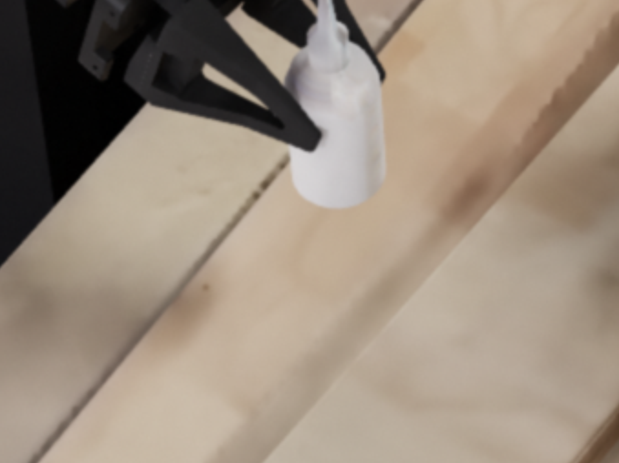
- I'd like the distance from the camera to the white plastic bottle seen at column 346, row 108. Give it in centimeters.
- 134 cm
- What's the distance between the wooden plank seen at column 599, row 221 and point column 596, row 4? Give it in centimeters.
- 22 cm
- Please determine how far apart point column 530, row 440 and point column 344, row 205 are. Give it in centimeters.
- 14 cm
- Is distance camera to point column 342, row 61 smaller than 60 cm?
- No
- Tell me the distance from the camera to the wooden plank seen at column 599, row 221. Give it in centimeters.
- 138 cm
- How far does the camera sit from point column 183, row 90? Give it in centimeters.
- 136 cm
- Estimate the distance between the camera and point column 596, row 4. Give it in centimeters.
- 157 cm
